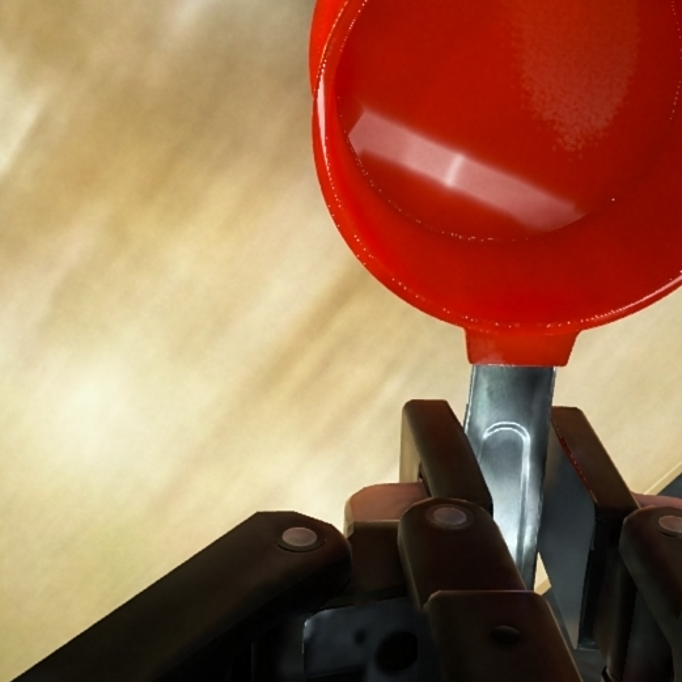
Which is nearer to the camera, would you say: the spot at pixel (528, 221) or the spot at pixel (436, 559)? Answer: spot at pixel (436, 559)
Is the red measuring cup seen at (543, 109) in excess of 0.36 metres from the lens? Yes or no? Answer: No.
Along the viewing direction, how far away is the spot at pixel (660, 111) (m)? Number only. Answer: 0.163
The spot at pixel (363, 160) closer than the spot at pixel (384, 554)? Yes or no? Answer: No.
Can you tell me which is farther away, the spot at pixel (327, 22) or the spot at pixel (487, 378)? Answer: spot at pixel (327, 22)
